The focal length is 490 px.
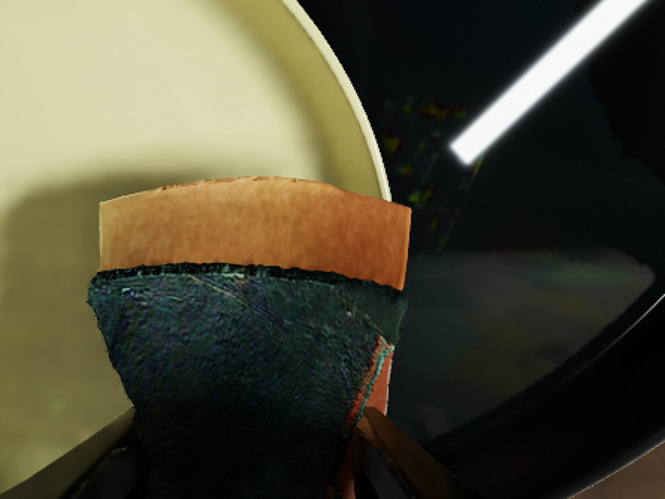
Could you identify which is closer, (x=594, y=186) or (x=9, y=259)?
(x=9, y=259)

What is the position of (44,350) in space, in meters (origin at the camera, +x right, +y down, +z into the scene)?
(-0.085, 0.030, 0.135)

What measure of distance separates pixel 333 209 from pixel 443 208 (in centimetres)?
6.1

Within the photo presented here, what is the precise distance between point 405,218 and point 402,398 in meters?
0.10

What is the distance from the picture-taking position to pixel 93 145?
11.9 cm

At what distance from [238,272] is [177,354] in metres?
0.02

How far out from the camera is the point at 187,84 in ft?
0.39

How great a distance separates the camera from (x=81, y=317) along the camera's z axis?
0.13m

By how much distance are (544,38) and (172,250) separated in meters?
0.11

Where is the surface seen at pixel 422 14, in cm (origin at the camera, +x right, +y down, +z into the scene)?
(2.1, -5.7, 12.6)

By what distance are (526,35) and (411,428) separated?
0.12m

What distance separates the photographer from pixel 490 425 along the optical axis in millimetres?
179

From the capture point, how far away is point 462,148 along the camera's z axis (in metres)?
0.14

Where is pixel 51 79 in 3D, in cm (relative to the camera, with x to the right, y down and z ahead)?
(-6.7, -4.1, 11.3)

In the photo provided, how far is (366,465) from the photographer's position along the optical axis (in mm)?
87

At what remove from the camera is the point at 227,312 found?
7.7 centimetres

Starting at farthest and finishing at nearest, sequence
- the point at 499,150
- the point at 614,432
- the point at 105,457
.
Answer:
1. the point at 614,432
2. the point at 499,150
3. the point at 105,457

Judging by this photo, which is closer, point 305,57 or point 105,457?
point 105,457

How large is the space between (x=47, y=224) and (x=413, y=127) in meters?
0.10

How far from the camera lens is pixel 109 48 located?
11.3cm

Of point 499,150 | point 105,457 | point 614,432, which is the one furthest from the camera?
point 614,432

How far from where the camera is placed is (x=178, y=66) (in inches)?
4.60
